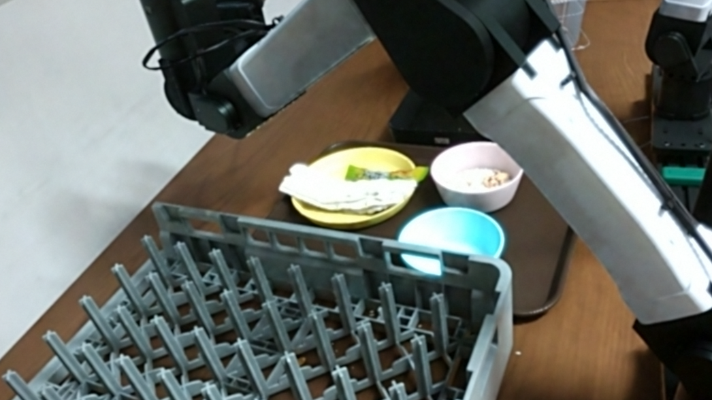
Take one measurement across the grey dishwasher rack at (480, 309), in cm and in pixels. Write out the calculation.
Real size ≈ 48.0 cm
Opposite edges: (7, 384), (500, 384)
Size in pixels = 500 − 7 = 493 px
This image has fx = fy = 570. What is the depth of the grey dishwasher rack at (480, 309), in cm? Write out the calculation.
Depth = focal length × real size / size in pixels = 570 × 48.0 / 493 = 55.5 cm
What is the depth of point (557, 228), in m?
0.71
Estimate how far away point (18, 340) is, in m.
0.74
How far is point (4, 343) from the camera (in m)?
0.73
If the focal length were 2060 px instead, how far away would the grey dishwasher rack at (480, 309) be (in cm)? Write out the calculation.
Depth = focal length × real size / size in pixels = 2060 × 48.0 / 493 = 200.6 cm
